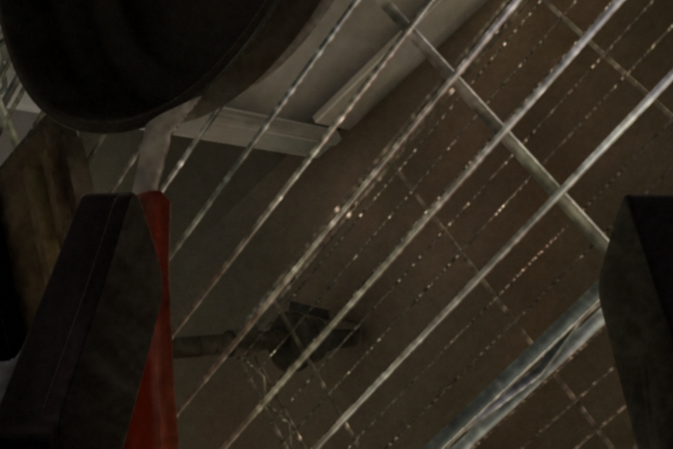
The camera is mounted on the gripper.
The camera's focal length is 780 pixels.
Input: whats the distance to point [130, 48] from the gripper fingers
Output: About 12.5 in.
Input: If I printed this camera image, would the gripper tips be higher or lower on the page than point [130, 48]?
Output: Lower.
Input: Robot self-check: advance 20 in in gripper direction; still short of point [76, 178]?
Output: Nope.
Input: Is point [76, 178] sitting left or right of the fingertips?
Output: Left.
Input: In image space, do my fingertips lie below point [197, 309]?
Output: Nope.
